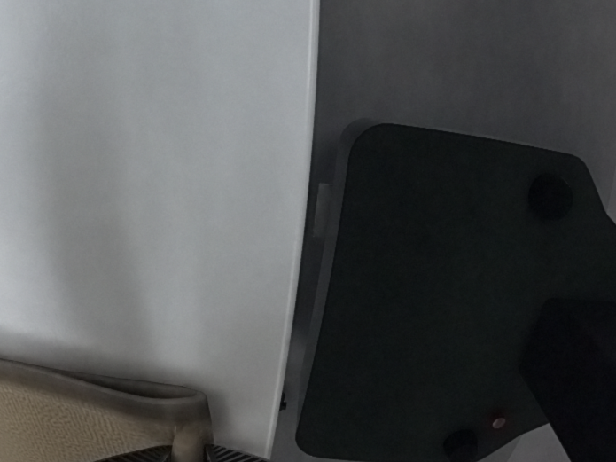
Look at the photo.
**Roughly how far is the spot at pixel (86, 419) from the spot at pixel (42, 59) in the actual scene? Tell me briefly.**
Close to 129 mm.

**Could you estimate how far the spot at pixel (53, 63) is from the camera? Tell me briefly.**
Around 103 mm.

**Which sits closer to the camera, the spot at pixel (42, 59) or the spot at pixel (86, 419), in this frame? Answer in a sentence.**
The spot at pixel (42, 59) is in front.

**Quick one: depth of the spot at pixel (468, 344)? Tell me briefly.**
656 mm.

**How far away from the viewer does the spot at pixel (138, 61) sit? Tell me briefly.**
104 mm, roughly.

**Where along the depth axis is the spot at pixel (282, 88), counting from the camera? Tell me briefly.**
About 107 mm.

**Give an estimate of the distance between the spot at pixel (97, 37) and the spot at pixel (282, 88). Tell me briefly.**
Estimated: 55 mm.

